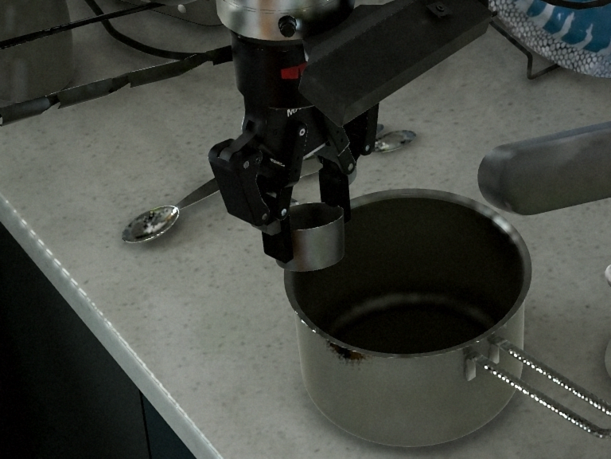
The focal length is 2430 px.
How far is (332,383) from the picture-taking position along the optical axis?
1666 millimetres

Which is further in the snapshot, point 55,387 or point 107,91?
point 55,387

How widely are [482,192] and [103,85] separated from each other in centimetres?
51.1

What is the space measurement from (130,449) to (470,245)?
1.239 feet

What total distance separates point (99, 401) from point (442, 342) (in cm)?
35.4

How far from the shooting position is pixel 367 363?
162.8 centimetres

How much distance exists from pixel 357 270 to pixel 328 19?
0.310 m

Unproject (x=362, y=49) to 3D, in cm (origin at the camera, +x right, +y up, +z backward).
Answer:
(3.5, 11.0, -148.5)

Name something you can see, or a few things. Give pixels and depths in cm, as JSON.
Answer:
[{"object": "silver scoop", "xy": [316, 244], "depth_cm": 161.4}, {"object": "silver measuring spoons", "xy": [162, 217], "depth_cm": 188.2}, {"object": "black power cord", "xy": [162, 55], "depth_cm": 201.4}, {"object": "silver saucepan", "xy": [414, 323], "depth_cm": 177.6}, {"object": "plate stand", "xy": [530, 68], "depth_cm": 197.2}]

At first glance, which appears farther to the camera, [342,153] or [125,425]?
[125,425]

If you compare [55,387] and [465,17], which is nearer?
[465,17]

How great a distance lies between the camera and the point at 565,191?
1061 millimetres

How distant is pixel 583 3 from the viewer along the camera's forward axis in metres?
1.630

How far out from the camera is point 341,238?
1629 mm

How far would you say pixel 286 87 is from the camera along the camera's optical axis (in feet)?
5.021

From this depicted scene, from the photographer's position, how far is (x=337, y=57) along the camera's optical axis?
1.476 meters

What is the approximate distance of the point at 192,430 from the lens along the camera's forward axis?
173.0 centimetres

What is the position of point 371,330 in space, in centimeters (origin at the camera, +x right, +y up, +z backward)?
(4.8, -7.4, -177.4)
